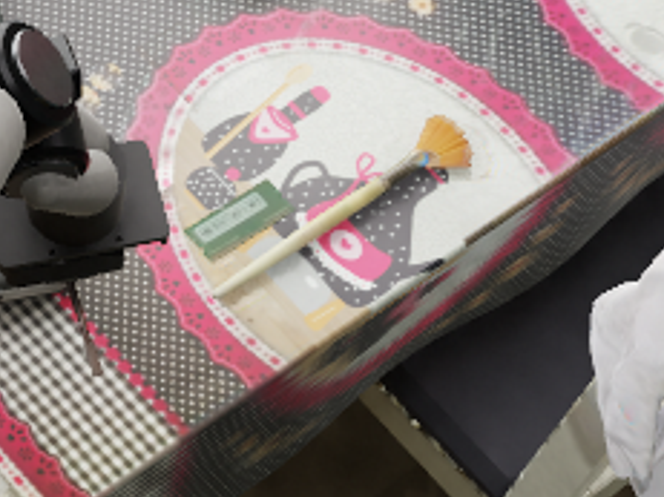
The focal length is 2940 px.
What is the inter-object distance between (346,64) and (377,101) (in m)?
0.04

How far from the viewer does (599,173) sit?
2011 millimetres

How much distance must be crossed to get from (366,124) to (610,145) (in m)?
0.17

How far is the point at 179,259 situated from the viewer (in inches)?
74.57

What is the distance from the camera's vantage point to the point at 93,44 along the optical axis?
77.63 inches

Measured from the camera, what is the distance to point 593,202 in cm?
206.0

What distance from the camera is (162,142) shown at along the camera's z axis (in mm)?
1939

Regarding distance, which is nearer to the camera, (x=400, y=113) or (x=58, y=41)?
(x=58, y=41)

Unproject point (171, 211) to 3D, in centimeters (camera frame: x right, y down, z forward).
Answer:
(-10.4, -2.4, 191.2)

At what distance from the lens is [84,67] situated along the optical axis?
1.96 meters

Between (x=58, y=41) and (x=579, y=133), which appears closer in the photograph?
(x=58, y=41)

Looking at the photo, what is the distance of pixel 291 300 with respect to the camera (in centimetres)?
188.9

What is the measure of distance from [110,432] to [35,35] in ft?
1.14

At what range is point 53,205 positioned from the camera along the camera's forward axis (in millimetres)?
1610

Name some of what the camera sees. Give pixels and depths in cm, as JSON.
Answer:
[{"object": "green memory module", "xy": [240, 225], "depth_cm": 191.1}, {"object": "cream handled fan brush", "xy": [452, 147], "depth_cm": 195.4}]

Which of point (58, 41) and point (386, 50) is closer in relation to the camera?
point (58, 41)

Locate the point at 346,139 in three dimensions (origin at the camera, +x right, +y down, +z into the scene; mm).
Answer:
(10, -73, 1957)

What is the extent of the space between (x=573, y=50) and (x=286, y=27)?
19.8 centimetres
